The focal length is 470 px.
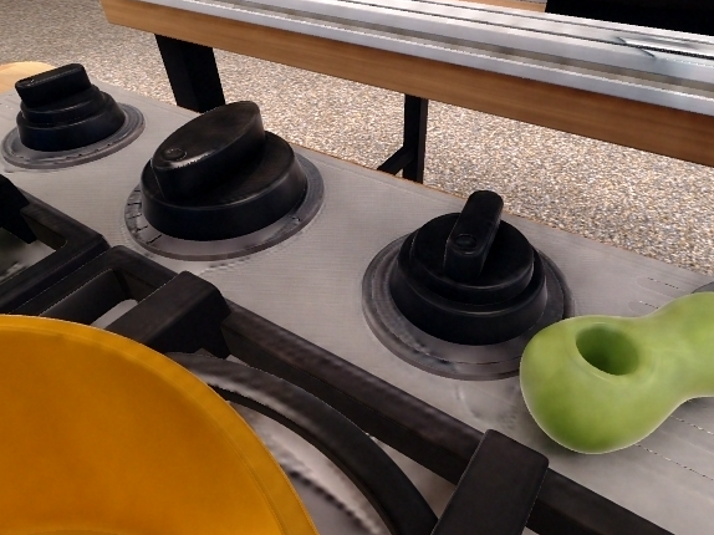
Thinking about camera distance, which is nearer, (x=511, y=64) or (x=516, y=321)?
(x=516, y=321)

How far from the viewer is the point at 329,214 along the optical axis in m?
0.137

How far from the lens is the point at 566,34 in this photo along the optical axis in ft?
0.737

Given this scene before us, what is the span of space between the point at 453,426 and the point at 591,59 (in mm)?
204

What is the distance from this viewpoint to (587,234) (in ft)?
3.127

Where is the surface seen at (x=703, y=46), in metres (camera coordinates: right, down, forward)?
(0.154, -0.098, 0.205)

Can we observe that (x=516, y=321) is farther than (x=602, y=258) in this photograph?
No

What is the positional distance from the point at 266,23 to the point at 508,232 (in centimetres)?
26.8

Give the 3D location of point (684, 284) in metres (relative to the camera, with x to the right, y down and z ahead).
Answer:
(0.080, 0.004, 0.112)

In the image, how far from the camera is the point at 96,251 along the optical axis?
0.117 m

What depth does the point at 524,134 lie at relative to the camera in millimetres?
1261

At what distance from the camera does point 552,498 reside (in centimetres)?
6.8

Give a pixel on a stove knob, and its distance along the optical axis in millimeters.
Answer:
[208, 168], 124 millimeters

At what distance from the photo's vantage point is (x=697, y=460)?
81 mm

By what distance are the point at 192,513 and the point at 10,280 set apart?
89 millimetres

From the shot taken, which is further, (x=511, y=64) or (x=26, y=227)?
(x=511, y=64)

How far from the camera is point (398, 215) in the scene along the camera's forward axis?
0.445 ft

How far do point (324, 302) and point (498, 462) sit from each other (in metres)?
0.059
